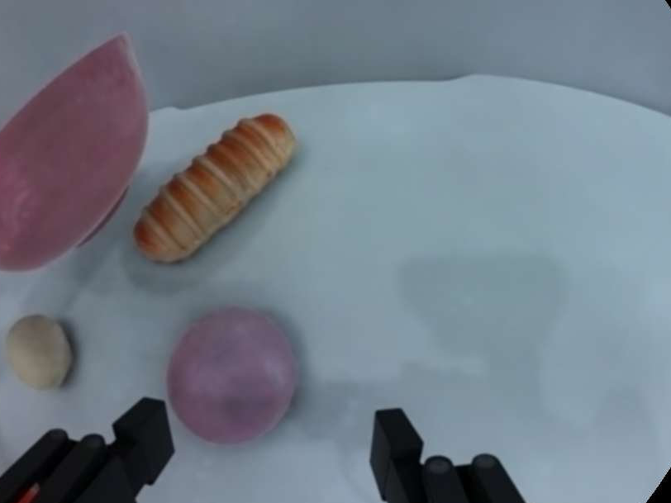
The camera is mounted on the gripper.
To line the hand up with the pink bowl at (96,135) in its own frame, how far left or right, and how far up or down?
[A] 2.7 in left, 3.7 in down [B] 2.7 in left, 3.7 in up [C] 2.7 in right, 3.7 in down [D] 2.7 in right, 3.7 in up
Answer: [B]
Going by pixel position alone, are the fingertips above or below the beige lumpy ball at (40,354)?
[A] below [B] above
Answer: [A]
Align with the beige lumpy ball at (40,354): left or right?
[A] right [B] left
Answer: [B]
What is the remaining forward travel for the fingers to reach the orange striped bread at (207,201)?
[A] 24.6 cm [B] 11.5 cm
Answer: [B]
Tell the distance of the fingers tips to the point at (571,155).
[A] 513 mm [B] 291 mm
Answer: [B]
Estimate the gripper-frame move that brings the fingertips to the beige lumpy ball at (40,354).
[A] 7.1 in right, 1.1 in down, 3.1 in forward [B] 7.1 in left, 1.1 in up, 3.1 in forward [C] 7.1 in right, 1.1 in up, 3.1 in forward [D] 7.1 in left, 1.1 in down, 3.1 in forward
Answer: [D]
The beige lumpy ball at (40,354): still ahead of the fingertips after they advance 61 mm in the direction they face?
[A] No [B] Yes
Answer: [B]
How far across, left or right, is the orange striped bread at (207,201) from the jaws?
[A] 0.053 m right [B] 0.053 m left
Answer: [B]
